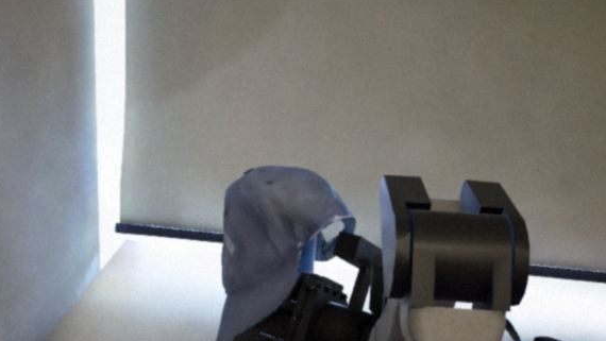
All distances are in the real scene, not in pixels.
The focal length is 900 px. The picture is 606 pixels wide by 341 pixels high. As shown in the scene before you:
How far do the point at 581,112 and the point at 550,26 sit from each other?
12.4cm

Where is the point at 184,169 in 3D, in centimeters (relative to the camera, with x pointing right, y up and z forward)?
(-16.9, 0.2, 128.6)

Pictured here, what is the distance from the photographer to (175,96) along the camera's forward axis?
124.6cm

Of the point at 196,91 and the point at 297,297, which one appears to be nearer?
the point at 297,297

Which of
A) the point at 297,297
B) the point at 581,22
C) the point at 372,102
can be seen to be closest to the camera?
the point at 297,297

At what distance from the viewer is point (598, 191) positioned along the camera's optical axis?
1.233 metres

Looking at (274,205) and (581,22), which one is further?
(581,22)

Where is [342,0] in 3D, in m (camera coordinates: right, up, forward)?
(0.052, 0.221, 1.173)

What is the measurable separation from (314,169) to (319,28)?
0.202m

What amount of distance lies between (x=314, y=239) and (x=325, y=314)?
0.143 m

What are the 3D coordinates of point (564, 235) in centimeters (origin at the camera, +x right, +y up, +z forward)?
(36.6, -9.1, 126.8)

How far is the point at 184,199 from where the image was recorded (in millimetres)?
1304

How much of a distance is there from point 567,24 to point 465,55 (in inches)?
5.22

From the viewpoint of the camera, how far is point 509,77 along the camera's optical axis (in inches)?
46.51

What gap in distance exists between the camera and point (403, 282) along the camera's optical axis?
599 millimetres

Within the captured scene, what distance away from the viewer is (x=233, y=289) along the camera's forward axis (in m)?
1.030

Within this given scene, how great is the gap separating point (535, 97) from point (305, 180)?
35.8cm

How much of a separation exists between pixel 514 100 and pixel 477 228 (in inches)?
24.53

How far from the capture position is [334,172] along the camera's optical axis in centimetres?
126.8

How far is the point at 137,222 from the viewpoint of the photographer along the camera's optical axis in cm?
132.5

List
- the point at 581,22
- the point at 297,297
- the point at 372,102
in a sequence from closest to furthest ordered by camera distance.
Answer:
the point at 297,297, the point at 581,22, the point at 372,102

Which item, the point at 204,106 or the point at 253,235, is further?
the point at 204,106

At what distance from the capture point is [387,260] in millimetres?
633
